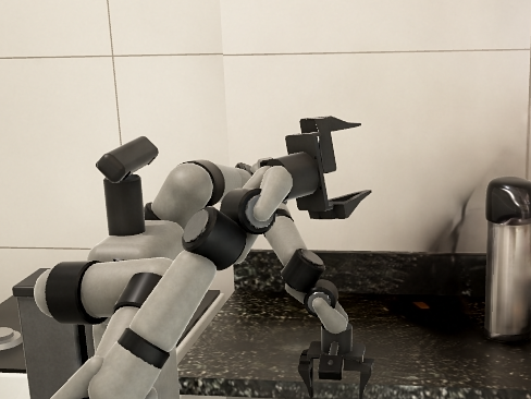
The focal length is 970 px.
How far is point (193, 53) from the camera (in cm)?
241.5
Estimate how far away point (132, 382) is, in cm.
116.3
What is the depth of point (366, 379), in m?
1.766
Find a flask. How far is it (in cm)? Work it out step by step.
Position in the image: (508, 222)
Edge pixels: (511, 341), (512, 175)
Span in the image = sqrt((512 - 511)^2 + (341 - 175)^2) = 166 px
Actual span ≈ 36.5 cm
Depth = focal length * actual span / span in the image = 970 * 36.5 / 166 = 213.3 cm
